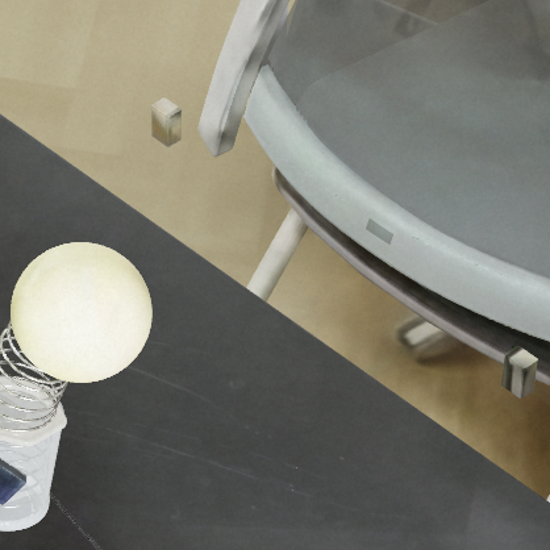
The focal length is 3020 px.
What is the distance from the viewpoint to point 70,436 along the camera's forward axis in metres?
1.880

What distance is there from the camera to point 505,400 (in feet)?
10.309

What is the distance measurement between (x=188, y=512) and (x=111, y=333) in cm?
31.7

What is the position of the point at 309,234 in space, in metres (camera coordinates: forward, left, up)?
(3.331, -0.038, 0.044)

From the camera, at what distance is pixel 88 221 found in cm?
206.1

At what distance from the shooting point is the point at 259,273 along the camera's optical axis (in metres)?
2.788

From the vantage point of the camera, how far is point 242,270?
3264 mm

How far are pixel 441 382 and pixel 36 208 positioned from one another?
45.26 inches

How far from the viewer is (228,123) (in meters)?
2.645

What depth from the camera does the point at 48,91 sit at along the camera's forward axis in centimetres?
349.0

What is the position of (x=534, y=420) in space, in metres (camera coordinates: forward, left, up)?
(3.122, -0.268, -0.150)

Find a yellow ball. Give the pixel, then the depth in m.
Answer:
(92, 336), 1.541 m

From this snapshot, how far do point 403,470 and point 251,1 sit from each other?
0.818m

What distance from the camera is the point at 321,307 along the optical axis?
10.595ft
